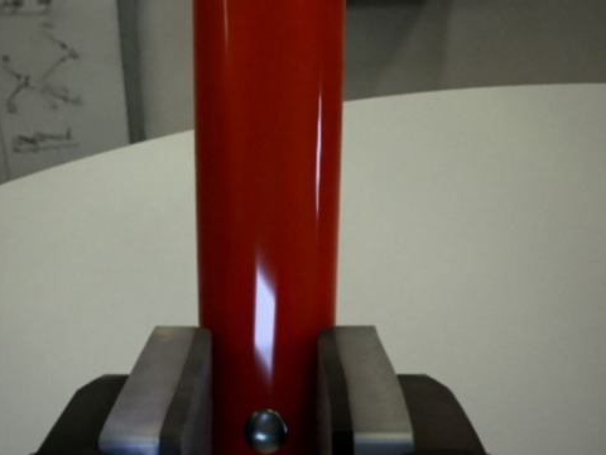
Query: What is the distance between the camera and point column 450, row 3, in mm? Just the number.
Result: 1202
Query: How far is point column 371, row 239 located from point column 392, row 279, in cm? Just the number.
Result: 2.6
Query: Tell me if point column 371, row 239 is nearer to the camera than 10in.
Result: nope
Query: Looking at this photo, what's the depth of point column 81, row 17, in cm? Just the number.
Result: 109.2
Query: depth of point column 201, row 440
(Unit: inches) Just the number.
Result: 3.6
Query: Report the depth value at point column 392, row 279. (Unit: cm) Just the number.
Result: 34.1
